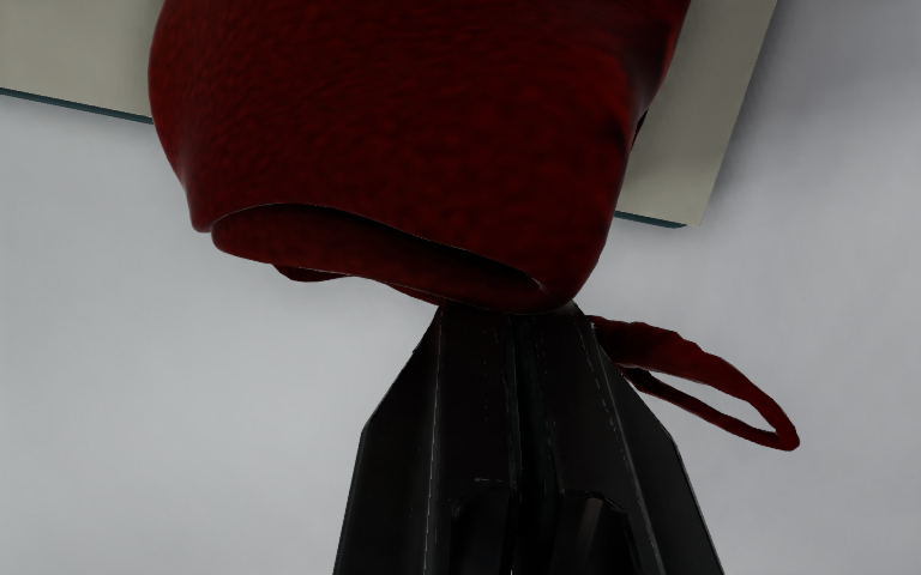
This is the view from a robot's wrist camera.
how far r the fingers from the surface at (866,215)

From the end effector fingertips to the surface at (866,215) it is 3.5 in.

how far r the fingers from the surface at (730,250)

From the end effector fingertips to the surface at (730,250) it is 2.5 in.

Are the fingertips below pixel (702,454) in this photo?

No.

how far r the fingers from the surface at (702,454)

From the end effector fingertips to the surface at (702,454) it is 3.4 in.

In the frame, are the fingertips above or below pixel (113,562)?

In the frame, the fingertips are above pixel (113,562).

